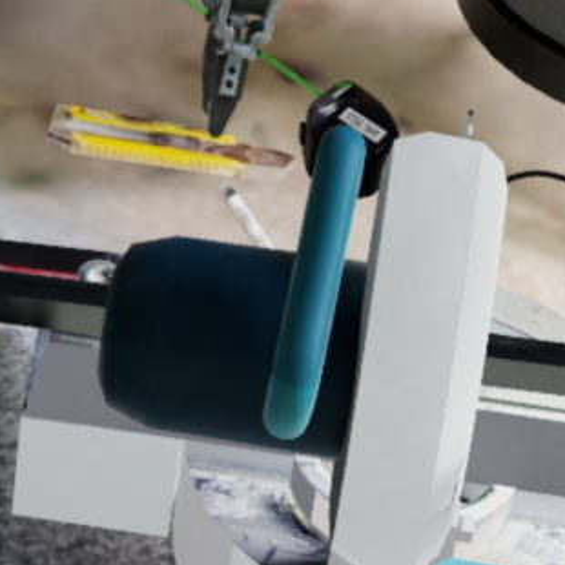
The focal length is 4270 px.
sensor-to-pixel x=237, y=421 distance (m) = 2.34
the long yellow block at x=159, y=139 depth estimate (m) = 2.99
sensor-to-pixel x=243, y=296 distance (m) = 2.32
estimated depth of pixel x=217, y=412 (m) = 2.33
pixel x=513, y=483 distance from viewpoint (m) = 2.65
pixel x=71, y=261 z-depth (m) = 2.85
